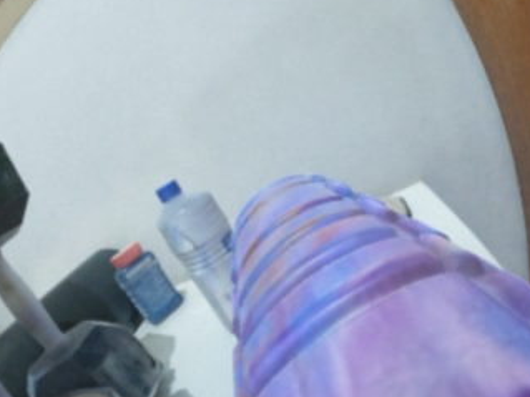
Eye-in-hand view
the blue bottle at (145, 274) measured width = 71 mm
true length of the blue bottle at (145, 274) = 104 mm
